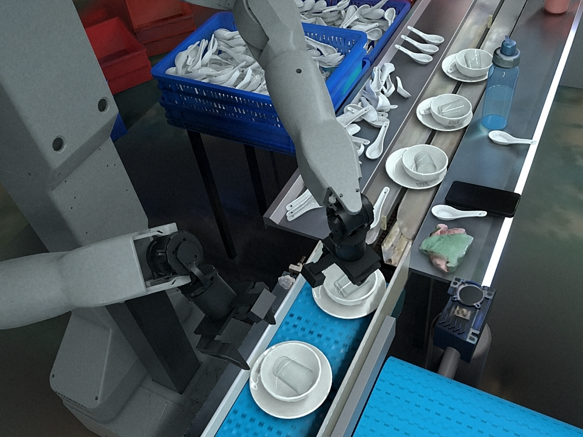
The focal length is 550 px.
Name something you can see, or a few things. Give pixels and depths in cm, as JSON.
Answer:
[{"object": "small drinking glass", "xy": [290, 374], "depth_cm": 99.5}, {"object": "dark blue gear motor", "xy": [465, 342], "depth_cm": 104.9}]

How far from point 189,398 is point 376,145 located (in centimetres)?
97.6

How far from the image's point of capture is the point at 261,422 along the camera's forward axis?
1.00m

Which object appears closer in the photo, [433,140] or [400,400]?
[400,400]

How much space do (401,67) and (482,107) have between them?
0.31m

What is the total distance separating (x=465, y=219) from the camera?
1.29m

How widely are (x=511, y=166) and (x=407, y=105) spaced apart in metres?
0.37

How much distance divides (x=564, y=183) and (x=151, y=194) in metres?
1.97

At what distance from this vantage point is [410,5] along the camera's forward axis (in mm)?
1996

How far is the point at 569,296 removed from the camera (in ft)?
6.82

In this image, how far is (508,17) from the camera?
1933mm

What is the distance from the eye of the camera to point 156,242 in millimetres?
807

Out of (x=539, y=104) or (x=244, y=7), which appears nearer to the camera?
(x=244, y=7)

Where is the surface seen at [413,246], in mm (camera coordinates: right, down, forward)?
(281, 63, 1253)

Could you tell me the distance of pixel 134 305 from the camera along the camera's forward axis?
4.566 ft

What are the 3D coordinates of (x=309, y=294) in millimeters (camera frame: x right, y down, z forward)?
(39, 165, 1186)

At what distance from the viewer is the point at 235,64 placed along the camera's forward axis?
1.91 metres

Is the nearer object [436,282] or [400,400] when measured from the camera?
[400,400]
